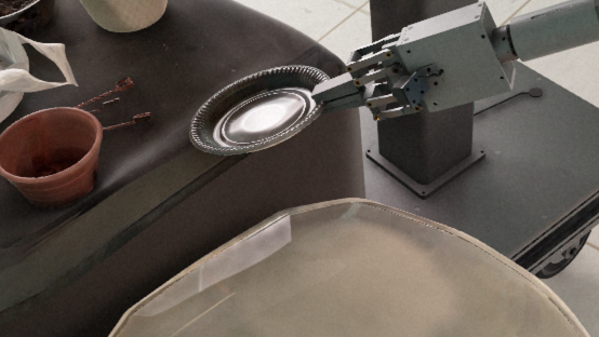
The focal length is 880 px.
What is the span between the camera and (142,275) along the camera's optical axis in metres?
1.067

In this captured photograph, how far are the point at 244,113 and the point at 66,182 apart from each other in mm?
229

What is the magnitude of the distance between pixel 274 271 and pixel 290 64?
306mm

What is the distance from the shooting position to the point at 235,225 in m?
1.152

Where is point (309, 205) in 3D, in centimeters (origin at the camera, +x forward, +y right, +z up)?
(113.3, 1.3, -4.8)

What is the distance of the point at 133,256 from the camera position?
1041mm

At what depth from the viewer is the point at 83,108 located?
3.865 ft

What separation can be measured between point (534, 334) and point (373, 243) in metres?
0.216

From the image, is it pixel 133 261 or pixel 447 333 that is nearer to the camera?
pixel 447 333

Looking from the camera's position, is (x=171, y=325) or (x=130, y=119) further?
(x=130, y=119)

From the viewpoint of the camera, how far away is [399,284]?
39.68 inches

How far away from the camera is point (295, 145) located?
116.4cm

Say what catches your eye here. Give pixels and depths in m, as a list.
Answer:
- terracotta pot (25, 152): 1.080 m
- round black tray (248, 129): 1.048 m
- round soil container (35, 24): 1.302 m

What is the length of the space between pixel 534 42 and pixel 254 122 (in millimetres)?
346

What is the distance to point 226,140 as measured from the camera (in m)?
1.040

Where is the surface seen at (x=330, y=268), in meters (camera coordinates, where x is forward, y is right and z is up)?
(1.030, 0.036, -0.117)

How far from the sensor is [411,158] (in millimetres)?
1687

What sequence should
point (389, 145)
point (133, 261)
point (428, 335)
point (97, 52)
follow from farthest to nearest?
point (389, 145) > point (97, 52) > point (133, 261) > point (428, 335)
